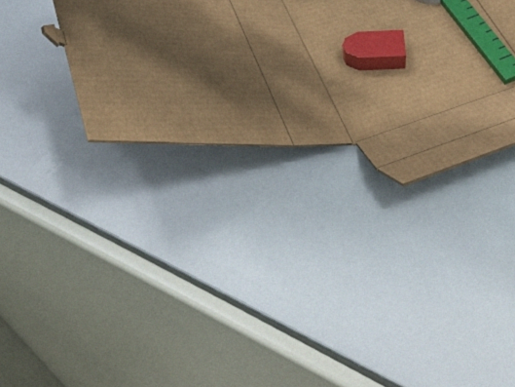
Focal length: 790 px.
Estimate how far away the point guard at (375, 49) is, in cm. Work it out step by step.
Real span ≈ 4.9 cm
Opposite edges: (342, 51), (404, 49)
Apparent span = √((404 - 342)² + (51 - 49)²) = 62 px
Depth = focal length · real span / apparent span = 790 · 4.9 / 62 = 62.4 cm
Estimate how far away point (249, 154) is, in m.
0.589
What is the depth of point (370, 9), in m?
0.675
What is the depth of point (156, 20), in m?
0.594
